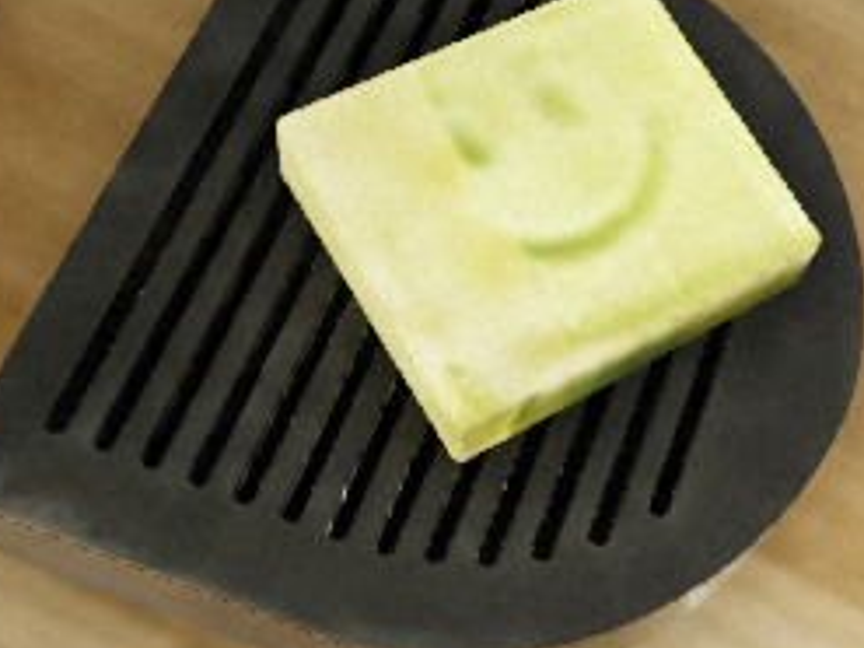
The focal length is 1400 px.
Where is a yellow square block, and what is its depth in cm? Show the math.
Location: (578, 162)
Endpoints: (356, 299), (726, 98)
Apparent size = √((726 − 356)² + (299 − 98)²) = 421 px
True size ≈ 6.1 cm
Depth = focal length × true size / apparent size = 1400 × 6.1 / 421 = 20.3 cm
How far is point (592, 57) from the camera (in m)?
0.201
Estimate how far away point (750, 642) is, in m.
0.220
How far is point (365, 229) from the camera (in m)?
0.185
